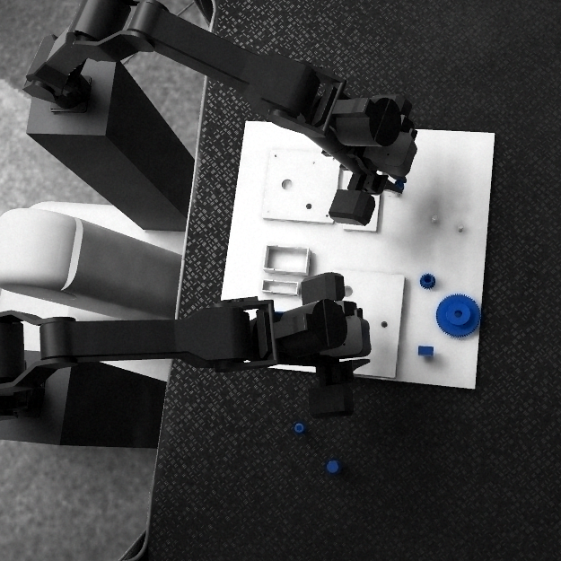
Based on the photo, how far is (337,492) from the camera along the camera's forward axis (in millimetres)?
1075

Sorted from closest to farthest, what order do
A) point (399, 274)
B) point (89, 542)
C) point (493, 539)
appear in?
point (493, 539) → point (399, 274) → point (89, 542)

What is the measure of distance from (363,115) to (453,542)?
0.58 metres

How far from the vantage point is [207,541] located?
1090 millimetres

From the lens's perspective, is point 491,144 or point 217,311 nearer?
point 217,311

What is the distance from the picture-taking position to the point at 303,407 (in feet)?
3.64

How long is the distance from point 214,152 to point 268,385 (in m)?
0.38

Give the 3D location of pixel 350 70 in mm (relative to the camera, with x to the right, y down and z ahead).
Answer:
(110, -330, 1215)

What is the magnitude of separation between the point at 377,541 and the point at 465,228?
1.524ft

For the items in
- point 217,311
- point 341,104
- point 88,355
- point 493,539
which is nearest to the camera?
point 88,355

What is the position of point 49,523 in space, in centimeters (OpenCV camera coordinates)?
(-58.7, 61.9, 194.8)

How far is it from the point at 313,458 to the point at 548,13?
761mm

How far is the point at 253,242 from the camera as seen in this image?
1173mm

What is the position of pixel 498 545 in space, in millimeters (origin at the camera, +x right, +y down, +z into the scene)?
(295, 358, 1020)

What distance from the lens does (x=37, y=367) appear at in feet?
2.64

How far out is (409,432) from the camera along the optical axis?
1.08 m

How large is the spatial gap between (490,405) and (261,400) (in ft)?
1.07

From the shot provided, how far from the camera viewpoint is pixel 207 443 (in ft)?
3.69

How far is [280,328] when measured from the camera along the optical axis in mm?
868

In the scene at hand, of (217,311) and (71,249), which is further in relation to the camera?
(71,249)

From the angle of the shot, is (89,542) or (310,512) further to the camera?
(89,542)

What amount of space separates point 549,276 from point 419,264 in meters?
0.18

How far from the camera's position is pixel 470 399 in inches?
42.15
